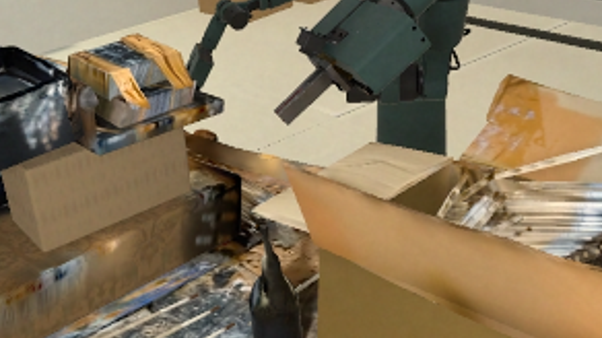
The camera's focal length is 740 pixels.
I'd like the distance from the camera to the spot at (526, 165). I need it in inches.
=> 28.0
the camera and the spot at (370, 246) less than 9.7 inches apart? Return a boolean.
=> false
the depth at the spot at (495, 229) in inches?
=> 26.9
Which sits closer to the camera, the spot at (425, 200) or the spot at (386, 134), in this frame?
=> spot at (425, 200)
